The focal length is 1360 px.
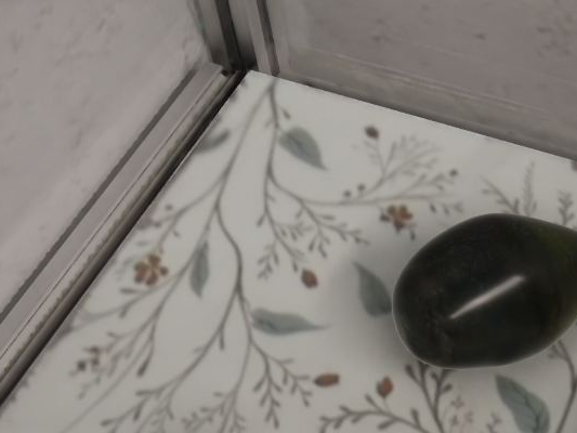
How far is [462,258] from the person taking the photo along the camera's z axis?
502 mm

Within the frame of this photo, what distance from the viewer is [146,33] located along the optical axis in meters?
0.668

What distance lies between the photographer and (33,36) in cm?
59.1

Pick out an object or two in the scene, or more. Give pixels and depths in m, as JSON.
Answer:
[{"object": "dark green avocado", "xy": [458, 276], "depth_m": 0.499}]

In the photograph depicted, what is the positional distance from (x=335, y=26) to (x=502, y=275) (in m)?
0.250

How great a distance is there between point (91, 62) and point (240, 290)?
0.448ft

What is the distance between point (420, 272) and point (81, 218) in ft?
0.704

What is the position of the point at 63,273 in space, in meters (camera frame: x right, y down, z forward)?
(-0.102, 0.026, 0.619)

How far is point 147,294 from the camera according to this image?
585 mm

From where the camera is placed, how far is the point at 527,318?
50.1cm

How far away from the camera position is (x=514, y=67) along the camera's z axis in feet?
2.193

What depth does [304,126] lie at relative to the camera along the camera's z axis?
0.637m

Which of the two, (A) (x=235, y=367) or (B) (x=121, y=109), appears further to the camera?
(B) (x=121, y=109)

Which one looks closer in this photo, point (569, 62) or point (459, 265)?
point (459, 265)

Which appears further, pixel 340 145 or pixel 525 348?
pixel 340 145

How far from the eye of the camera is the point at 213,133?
25.29 inches

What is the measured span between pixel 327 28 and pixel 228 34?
2.04 inches

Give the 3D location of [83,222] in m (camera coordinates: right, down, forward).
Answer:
(-0.096, 0.003, 0.637)
